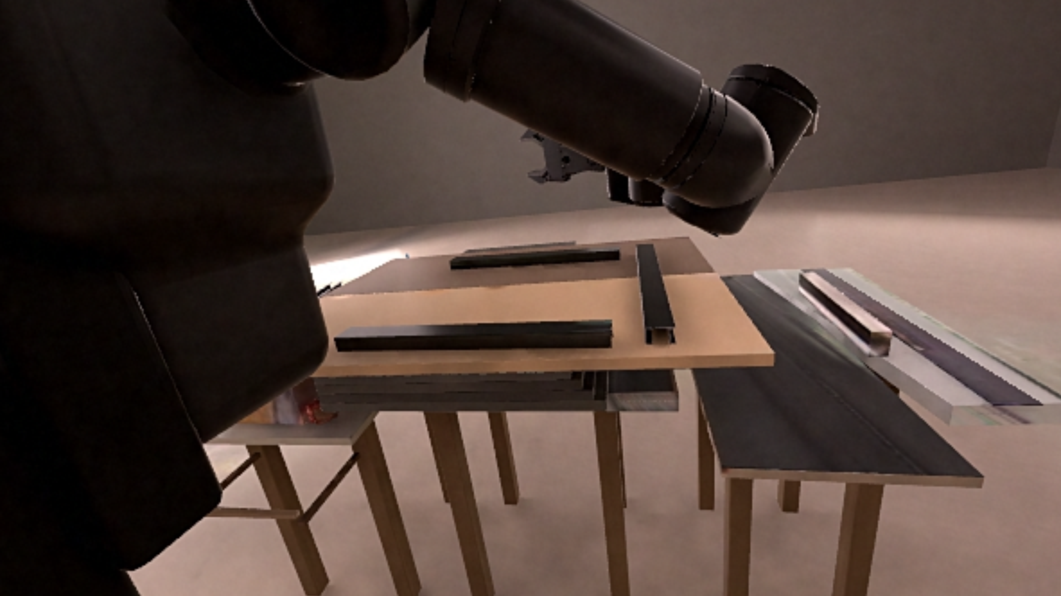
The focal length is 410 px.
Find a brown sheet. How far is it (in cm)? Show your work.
Location: (677, 250)
Opposite edges: (360, 275), (701, 254)
Size in pixels = √((701 - 360)² + (275 - 254)²) = 342 px
Real size ≈ 81.2 cm
Depth = focal length · real size / size in pixels = 410 · 81.2 / 342 = 97.3 cm
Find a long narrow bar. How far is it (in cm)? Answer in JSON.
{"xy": [875, 345], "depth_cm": 73.9}
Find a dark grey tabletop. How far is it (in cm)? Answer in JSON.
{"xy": [758, 420], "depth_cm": 64.6}
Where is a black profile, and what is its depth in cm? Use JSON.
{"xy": [652, 316], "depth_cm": 54.2}
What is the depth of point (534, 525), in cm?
139.5
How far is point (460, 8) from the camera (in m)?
0.224
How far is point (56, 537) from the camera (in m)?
0.225
